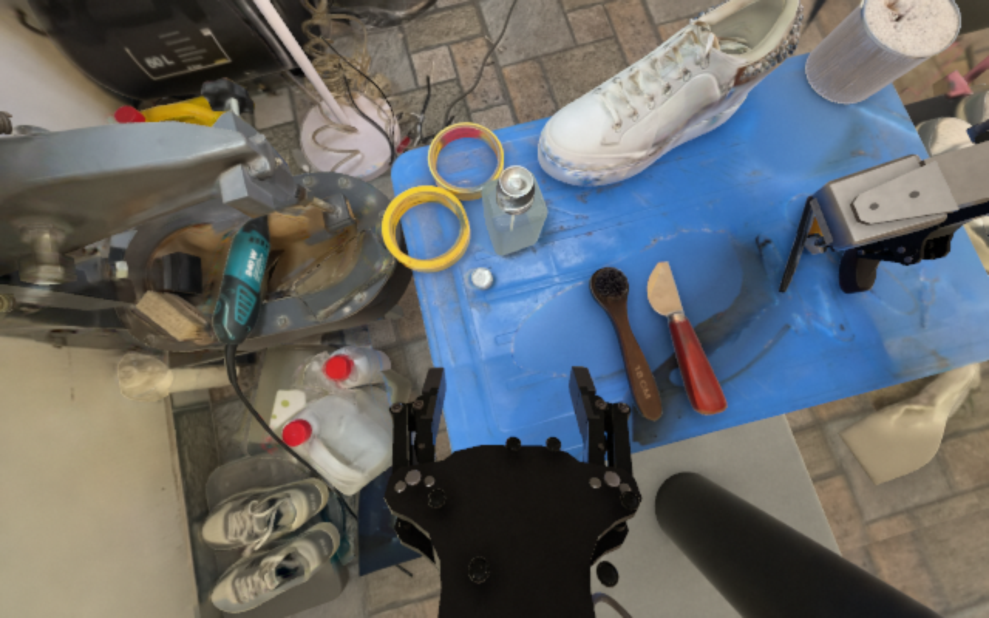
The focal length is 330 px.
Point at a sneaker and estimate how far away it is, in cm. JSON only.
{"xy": [254, 509], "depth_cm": 71.4}
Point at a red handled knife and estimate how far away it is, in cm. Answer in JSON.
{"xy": [702, 379], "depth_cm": 33.9}
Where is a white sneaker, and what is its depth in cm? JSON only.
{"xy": [603, 152], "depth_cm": 35.9}
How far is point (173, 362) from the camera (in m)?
0.71
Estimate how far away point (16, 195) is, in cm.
25.4
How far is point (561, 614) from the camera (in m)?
0.09
